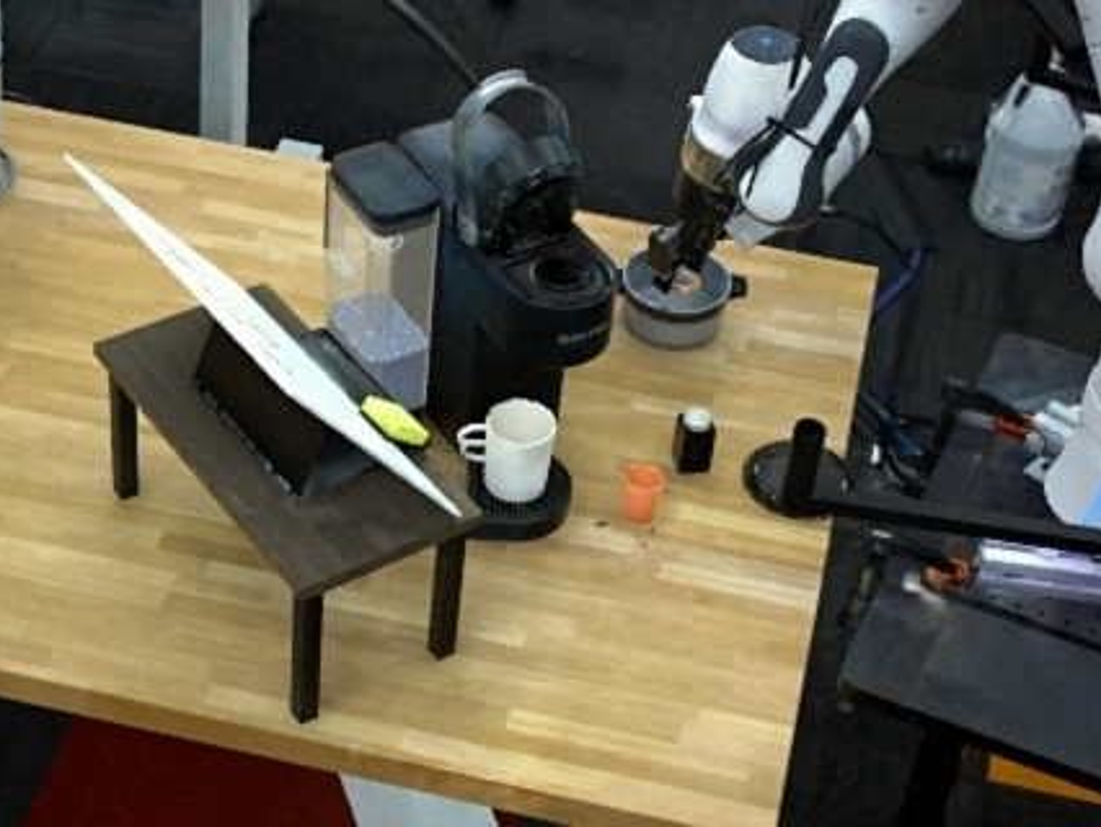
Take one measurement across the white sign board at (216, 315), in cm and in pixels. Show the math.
Real size ~ 40.6 cm
Edge pixels: (64, 156), (365, 472)
Size in pixels = sqrt((365 - 64)**2 + (472 - 156)**2) = 436 px
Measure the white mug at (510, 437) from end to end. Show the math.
Real size ~ 9.6 cm
Edge pixels: (491, 410), (545, 486)
Size in pixels = sqrt((545 - 491)**2 + (486 - 410)**2) = 93 px
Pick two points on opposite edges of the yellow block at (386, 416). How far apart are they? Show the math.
Real size ~ 6.7 cm
Edge pixels: (368, 398), (418, 447)
Size in pixels = sqrt((418 - 368)**2 + (447 - 398)**2) = 70 px
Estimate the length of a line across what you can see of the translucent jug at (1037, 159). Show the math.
Real size ~ 16.2 cm
Edge pixels: (982, 143), (1074, 170)
Size in pixels = sqrt((1074 - 982)**2 + (170 - 143)**2) = 96 px
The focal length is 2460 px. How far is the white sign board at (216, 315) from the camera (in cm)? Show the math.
Distance = focal length * real size / size in pixels = 2460 * 40.6 / 436 = 229.1 cm
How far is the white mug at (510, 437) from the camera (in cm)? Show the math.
Distance = focal length * real size / size in pixels = 2460 * 9.6 / 93 = 253.9 cm
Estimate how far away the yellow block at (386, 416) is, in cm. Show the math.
Distance = focal length * real size / size in pixels = 2460 * 6.7 / 70 = 235.5 cm
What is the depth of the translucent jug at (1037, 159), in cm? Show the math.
Distance = focal length * real size / size in pixels = 2460 * 16.2 / 96 = 415.1 cm
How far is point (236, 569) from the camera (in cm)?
249.8
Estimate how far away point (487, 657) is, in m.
2.43
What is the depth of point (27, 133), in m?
3.05
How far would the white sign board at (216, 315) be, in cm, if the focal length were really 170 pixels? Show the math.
Distance = focal length * real size / size in pixels = 170 * 40.6 / 436 = 15.8 cm
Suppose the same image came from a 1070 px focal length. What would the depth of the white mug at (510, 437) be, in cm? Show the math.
Distance = focal length * real size / size in pixels = 1070 * 9.6 / 93 = 110.5 cm
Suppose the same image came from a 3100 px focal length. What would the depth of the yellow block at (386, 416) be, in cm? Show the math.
Distance = focal length * real size / size in pixels = 3100 * 6.7 / 70 = 296.7 cm
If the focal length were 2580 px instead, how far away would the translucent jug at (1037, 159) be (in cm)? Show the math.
Distance = focal length * real size / size in pixels = 2580 * 16.2 / 96 = 435.4 cm
